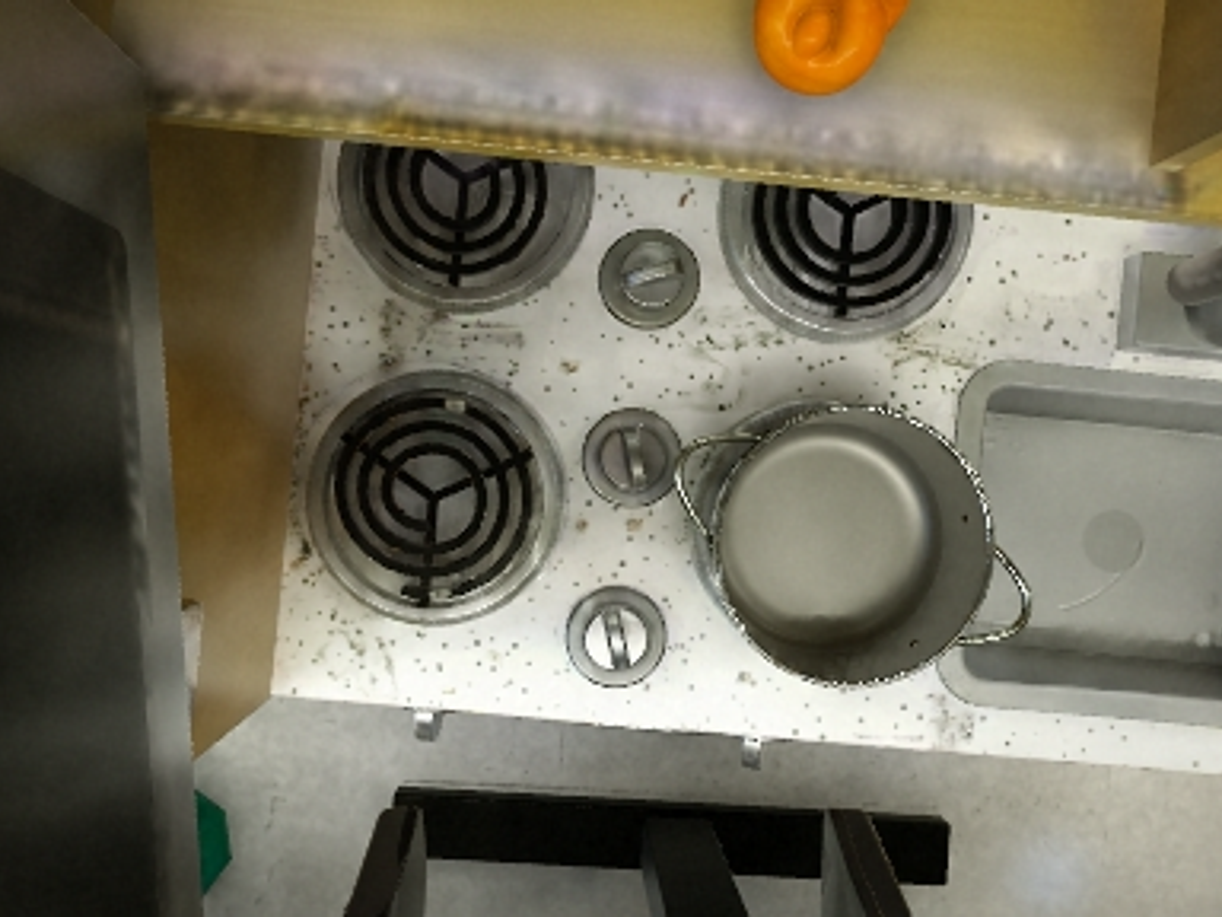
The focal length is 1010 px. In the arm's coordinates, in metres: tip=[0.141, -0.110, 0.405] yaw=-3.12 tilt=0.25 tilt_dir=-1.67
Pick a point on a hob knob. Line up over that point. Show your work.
Hob knob: pixel (641, 456)
Where the gripper would land: (578, 580)
Gap right in the image ≈ 0.032 m
Gap up in the image ≈ 0.065 m
Image right, in the arm's axes = (cos(yaw), sin(yaw)) = (cos(-3.12), sin(-3.12)) = (-1.000, -0.022)
Image up, in the arm's axes = (-sin(yaw), cos(yaw)) = (0.022, -1.000)
Move = gap right × image right + gap up × image up = 0.032 × (-1.000, -0.022) + 0.065 × (0.022, -1.000) = (-0.031, -0.066) m
Goal = tip + move = (0.141, -0.110) + (-0.031, -0.066) = (0.110, -0.176) m
Distance to move = √((-0.031)² + (-0.066)²) = 0.073 m
Already lined up (within 0.02 m)? 0.073 ≥ 0.02, so no
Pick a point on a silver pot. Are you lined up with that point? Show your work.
Silver pot: pixel (835, 555)
Where the gripper would land: (578, 580)
Gap right in the image ≈ 0.132 m
Gap up in the image ≈ 0.014 m
Image right, in the arm's axes = (cos(yaw), sin(yaw)) = (cos(-3.12), sin(-3.12)) = (-1.000, -0.022)
Image up, in the arm's axes = (-sin(yaw), cos(yaw)) = (0.022, -1.000)
Move = gap right × image right + gap up × image up = 0.132 × (-1.000, -0.022) + 0.014 × (0.022, -1.000) = (-0.132, -0.017) m
Goal = tip + move = (0.141, -0.110) + (-0.132, -0.017) = (0.009, -0.127) m
Distance to move = √((-0.132)² + (-0.017)²) = 0.133 m
Lined up (within 0.02 m)? 0.133 ≥ 0.02, so no
